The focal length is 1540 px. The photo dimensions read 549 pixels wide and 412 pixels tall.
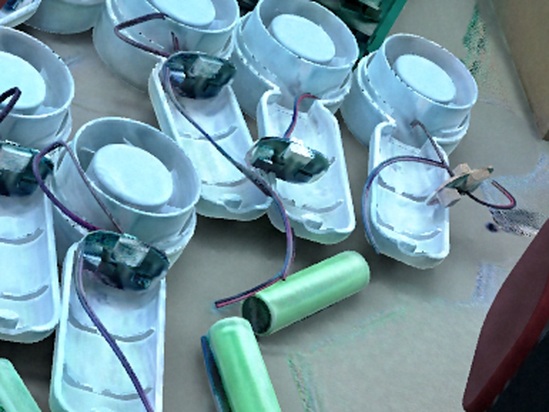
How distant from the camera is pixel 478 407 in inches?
9.46

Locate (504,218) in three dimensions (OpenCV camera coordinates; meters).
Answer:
(0.086, 0.005, 0.576)

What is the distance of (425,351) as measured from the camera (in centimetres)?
50.0

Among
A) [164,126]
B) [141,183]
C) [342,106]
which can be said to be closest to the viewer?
[141,183]

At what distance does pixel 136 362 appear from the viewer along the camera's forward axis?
427 millimetres

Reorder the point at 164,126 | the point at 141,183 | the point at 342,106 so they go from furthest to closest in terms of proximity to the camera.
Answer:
the point at 342,106, the point at 164,126, the point at 141,183

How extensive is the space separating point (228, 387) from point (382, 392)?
6.2 cm

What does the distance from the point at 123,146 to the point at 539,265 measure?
0.236 metres

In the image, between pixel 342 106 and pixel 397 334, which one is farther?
pixel 342 106

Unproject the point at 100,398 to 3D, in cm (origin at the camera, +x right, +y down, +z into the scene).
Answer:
(-4.7, 5.2, 41.5)

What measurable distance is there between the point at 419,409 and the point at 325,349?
0.035m

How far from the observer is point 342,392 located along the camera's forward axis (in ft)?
1.539

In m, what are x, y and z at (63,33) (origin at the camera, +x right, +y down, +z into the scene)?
(-0.072, -0.059, 0.532)

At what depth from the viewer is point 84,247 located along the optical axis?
0.430 meters

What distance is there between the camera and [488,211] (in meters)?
0.574

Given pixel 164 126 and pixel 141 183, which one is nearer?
pixel 141 183

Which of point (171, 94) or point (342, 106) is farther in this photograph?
point (342, 106)

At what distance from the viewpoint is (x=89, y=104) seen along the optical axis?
513mm

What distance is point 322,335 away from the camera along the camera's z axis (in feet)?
1.587

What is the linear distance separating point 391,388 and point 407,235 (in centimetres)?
6.6

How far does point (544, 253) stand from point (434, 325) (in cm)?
26.8

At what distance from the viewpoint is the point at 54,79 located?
1.557ft

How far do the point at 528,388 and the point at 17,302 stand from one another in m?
0.221
